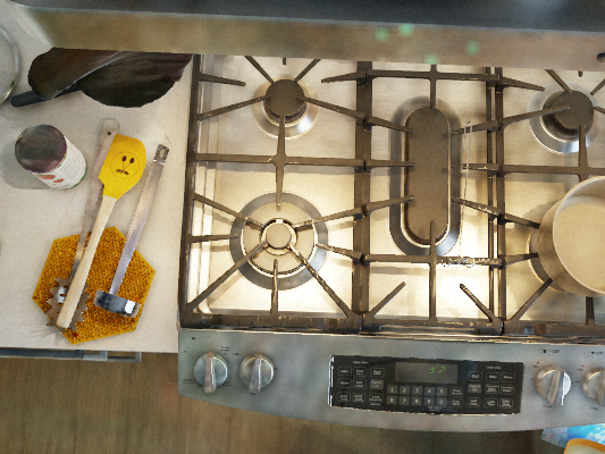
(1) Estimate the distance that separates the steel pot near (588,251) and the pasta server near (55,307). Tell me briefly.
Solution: I'd say 32.5 inches.
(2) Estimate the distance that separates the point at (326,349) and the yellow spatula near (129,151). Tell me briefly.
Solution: I'd say 17.7 inches.
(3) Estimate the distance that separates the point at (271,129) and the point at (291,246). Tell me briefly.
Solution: I'd say 8.8 inches.
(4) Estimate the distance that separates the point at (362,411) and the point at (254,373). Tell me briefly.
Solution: I'd say 7.2 inches.
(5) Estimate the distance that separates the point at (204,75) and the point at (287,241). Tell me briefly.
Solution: I'd say 11.7 inches.
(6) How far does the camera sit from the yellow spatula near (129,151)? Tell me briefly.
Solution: 47.5 inches, roughly.
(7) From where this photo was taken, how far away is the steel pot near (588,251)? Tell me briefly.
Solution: About 44.8 inches.
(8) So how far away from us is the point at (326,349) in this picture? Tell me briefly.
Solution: It's 44.5 inches away.
